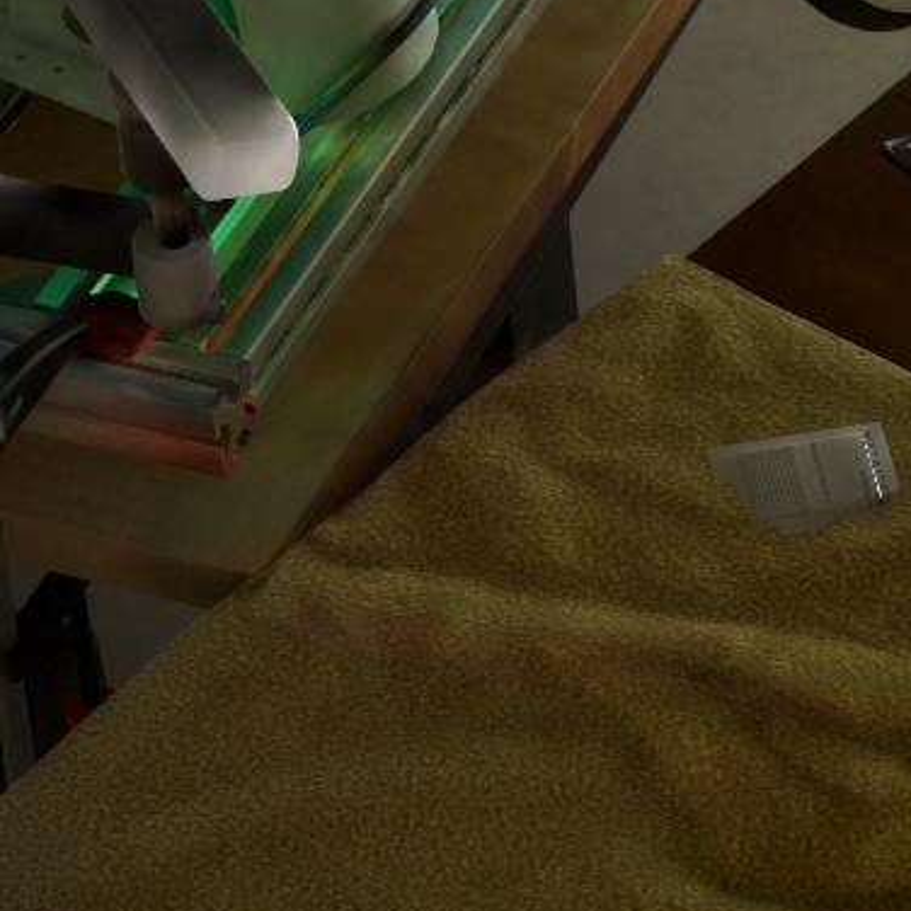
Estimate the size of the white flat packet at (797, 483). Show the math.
Actual span ~ 7.1 cm
Opposite edges: (739, 493), (893, 467)
Apparent span = sqrt((893 - 739)**2 + (493 - 467)**2) = 156 px
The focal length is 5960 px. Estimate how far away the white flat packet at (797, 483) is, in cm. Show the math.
Depth = focal length * actual span / apparent span = 5960 * 7.1 / 156 = 271.3 cm
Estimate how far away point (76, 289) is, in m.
2.68
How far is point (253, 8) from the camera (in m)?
2.75
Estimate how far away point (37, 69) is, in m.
2.82
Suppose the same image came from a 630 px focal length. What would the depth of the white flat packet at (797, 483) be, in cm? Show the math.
Depth = focal length * actual span / apparent span = 630 * 7.1 / 156 = 28.7 cm
